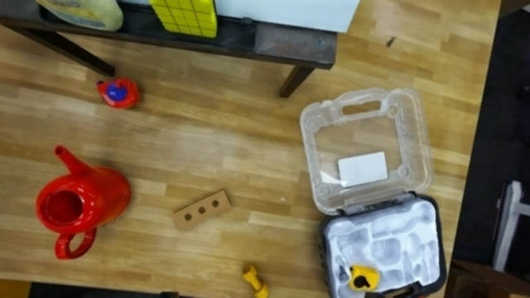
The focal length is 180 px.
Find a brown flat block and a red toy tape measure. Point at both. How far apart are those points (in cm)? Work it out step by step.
Brown flat block: at (224, 200), depth ≈ 39.1 cm
Red toy tape measure: at (116, 94), depth ≈ 34.0 cm
Gap across the image ≈ 28.2 cm
Depth gap = 39.1 − 34.0 = 5.1 cm
Straight-line distance = √(gap across the image² + depth gap²) = √(28.2² + 5.1²) = 28.7 cm
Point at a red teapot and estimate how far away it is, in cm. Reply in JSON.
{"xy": [90, 198], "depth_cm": 29.3}
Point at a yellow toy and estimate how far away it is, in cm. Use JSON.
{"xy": [363, 280], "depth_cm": 40.1}
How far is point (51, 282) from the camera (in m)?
0.359
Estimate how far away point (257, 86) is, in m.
0.406
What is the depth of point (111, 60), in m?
0.368
